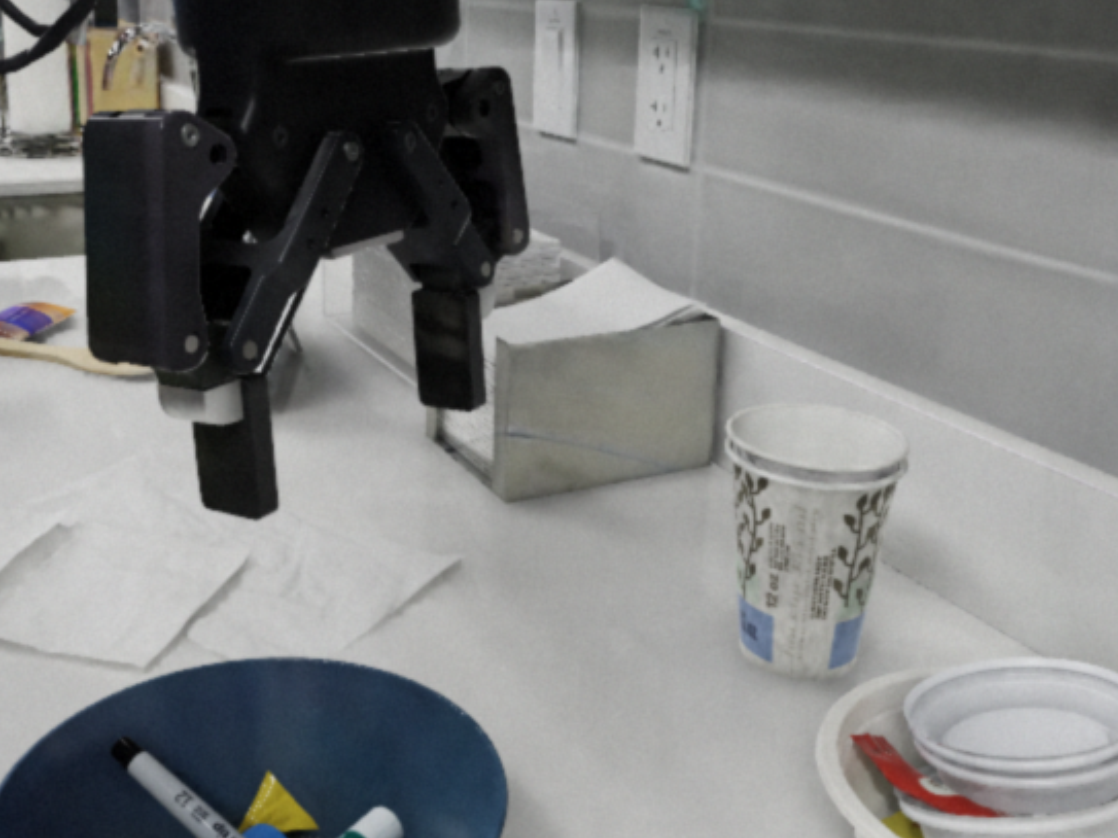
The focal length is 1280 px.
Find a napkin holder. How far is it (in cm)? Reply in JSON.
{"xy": [631, 419], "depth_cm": 87.6}
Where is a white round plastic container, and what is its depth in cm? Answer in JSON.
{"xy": [1001, 797], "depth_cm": 48.2}
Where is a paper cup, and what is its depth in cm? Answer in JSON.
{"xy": [818, 598], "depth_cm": 62.9}
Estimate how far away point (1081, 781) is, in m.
0.466
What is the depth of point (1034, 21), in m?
0.669
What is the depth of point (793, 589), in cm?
63.0
